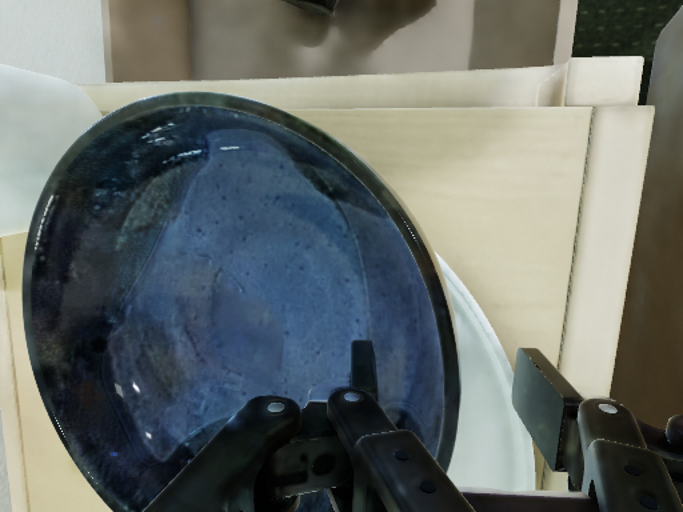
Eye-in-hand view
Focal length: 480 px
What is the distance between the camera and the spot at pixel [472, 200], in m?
I'd say 0.197m.
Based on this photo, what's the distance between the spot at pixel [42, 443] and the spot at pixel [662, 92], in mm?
approx 749mm
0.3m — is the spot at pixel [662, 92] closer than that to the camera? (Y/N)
N.
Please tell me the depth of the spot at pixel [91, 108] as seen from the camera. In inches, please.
About 10.0in.
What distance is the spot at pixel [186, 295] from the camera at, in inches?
Depth: 9.3in.
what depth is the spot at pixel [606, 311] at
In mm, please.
Close to 181mm.
